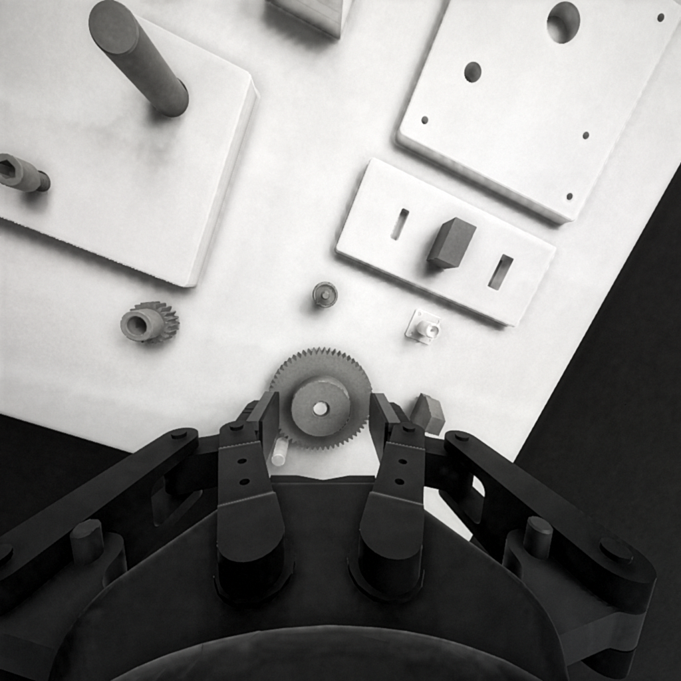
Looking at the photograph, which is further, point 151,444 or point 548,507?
point 151,444

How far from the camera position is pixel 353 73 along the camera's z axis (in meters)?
0.144

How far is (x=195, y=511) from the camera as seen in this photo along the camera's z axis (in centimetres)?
19.3

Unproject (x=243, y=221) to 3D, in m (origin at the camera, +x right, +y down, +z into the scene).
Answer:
(-0.053, -0.065, 0.154)

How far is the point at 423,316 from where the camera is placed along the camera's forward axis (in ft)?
0.554

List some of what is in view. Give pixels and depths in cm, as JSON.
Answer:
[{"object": "small grey gear", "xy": [142, 320], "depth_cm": 15.3}, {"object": "socket head screw", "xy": [23, 181], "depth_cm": 12.0}, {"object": "dark gray cylinder", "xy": [115, 24], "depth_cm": 9.4}, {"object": "gray angular block", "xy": [431, 413], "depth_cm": 15.7}, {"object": "large gray gear", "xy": [296, 399], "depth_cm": 15.4}]

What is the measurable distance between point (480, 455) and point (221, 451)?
0.082 meters

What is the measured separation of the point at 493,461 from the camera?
9.1 centimetres

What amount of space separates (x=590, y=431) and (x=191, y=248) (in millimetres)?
285

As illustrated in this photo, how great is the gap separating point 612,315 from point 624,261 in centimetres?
3.6

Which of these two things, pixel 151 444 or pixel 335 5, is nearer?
pixel 151 444

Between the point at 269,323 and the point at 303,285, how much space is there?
3.0cm

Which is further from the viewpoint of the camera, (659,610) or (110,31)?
(659,610)

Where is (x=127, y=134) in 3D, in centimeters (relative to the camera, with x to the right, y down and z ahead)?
(-9.9, -9.5, 13.1)

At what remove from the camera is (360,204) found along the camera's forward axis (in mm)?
148

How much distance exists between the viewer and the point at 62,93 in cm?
12.6

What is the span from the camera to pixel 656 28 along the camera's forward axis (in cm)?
14.2

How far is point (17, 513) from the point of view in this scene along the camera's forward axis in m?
0.185
